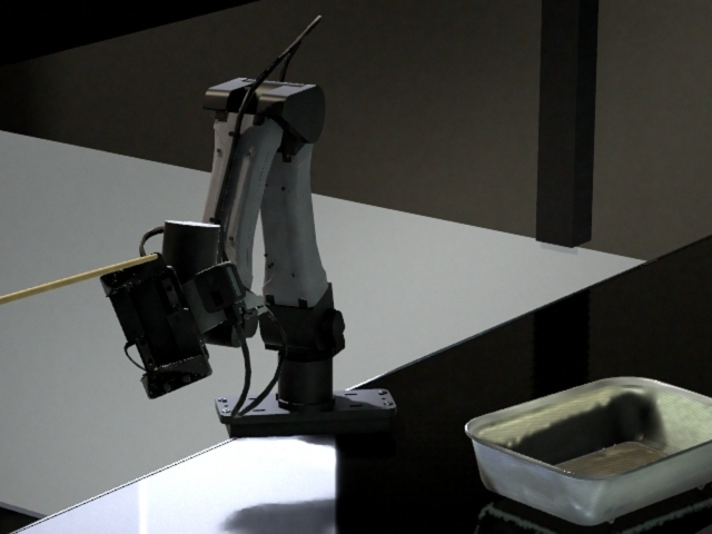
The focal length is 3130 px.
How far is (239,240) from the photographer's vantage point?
3245 mm

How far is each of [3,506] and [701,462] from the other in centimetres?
84.3

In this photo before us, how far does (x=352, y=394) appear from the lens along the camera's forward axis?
3571 mm

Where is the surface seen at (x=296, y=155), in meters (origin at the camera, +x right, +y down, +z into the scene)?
(-0.064, -0.120, 3.351)

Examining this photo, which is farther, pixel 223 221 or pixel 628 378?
pixel 628 378

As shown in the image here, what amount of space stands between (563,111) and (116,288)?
4.585ft

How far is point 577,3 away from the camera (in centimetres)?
423.5

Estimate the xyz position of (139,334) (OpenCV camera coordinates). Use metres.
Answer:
(-0.214, 0.066, 3.085)

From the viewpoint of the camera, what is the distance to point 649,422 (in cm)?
347.7

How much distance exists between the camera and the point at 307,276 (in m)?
3.433

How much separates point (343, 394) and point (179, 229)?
480 millimetres

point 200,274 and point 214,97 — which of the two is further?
point 214,97

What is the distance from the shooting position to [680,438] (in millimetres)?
3443

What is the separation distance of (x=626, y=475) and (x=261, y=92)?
566 mm

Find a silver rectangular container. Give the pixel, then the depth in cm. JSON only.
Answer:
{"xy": [587, 437], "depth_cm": 344.6}

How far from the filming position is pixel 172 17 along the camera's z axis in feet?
7.860

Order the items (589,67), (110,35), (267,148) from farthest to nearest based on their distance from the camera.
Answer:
(589,67)
(267,148)
(110,35)

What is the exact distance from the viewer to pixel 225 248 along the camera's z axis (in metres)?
3.240
